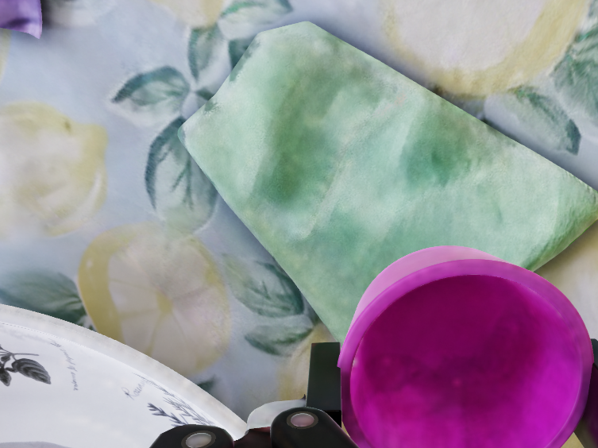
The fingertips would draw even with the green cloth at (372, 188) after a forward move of 11.2 cm.
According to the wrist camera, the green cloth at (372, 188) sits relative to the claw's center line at 2.8 cm up.
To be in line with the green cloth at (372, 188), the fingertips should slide 1.4 cm left.
